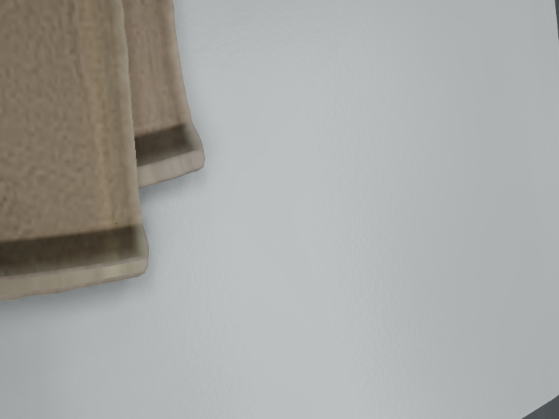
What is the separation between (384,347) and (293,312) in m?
0.06

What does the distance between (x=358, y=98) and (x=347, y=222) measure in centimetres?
5.6

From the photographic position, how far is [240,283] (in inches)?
13.23

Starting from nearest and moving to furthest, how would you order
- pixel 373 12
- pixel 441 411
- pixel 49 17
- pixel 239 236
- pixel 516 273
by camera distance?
pixel 49 17 < pixel 239 236 < pixel 373 12 < pixel 441 411 < pixel 516 273

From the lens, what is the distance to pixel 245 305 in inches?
13.31

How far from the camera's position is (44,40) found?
0.27m

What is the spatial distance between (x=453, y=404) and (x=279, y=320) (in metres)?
0.12

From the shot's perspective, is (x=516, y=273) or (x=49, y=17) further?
(x=516, y=273)

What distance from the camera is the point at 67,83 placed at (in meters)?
0.28

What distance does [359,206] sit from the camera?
1.228ft

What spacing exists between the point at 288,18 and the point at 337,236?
0.10 metres

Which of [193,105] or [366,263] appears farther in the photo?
[366,263]

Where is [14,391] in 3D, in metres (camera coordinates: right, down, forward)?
(-0.091, 0.063, 0.280)

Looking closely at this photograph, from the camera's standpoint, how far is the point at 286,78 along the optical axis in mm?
345

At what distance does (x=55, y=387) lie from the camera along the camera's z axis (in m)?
0.29

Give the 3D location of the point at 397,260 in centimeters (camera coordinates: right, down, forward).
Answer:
(5.6, 2.4, 39.1)

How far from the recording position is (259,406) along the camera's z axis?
34.5 centimetres

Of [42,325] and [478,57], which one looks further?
[478,57]

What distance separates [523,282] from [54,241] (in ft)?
0.90

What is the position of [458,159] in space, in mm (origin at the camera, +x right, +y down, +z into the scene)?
(89, -25, 414)

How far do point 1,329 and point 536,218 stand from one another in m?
0.30

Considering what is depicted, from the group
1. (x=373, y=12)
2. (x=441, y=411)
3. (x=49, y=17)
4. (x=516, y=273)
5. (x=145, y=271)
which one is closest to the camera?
(x=49, y=17)

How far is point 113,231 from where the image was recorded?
288mm
